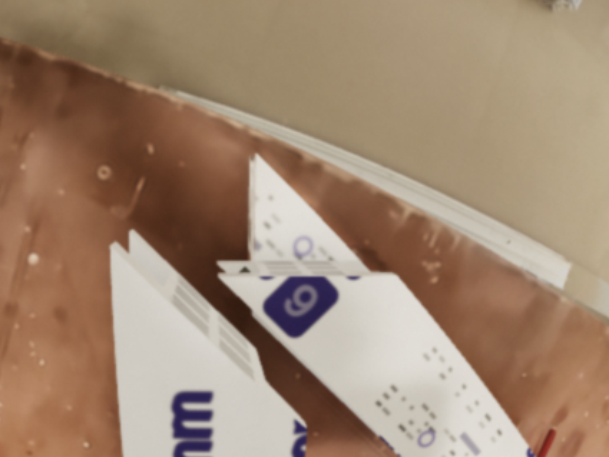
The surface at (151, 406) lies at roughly 0.123m from the camera.
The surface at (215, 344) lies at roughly 0.127m from the camera.
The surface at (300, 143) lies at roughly 1.069m from the camera.
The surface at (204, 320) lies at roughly 0.137m from the camera.
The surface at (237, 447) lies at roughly 0.129m from the camera.
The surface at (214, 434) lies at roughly 0.128m from the camera.
